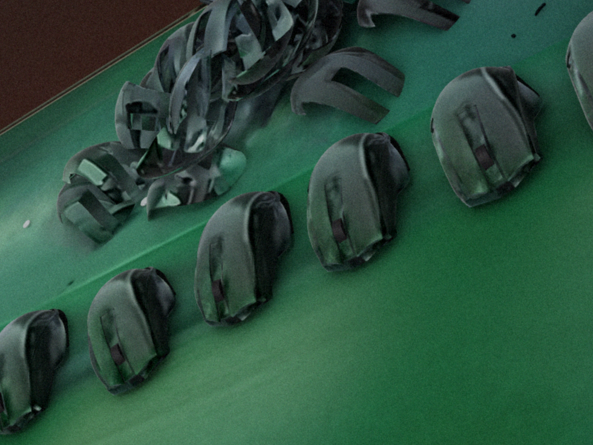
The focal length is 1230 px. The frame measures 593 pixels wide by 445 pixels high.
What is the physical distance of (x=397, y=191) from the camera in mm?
825

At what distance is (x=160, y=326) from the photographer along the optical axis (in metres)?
0.911

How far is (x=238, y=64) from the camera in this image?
1077 mm

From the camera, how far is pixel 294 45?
3.229 ft

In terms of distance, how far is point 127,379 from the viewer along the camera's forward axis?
894 mm

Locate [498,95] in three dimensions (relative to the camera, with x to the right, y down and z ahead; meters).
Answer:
(0.125, -0.079, 0.765)

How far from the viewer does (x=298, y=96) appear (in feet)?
3.086

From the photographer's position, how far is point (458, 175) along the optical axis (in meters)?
0.769

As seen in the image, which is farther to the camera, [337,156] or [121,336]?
[121,336]

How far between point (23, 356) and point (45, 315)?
0.052 metres

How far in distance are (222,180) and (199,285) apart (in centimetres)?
12.6

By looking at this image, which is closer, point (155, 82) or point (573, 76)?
point (573, 76)

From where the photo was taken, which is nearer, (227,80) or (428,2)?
(428,2)

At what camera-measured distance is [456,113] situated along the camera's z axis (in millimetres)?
776

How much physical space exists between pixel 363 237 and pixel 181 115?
25.1 centimetres

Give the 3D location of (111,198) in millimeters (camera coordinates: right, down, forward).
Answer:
(-159, -20, 1060)

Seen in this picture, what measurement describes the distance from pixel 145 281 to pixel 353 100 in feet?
0.675
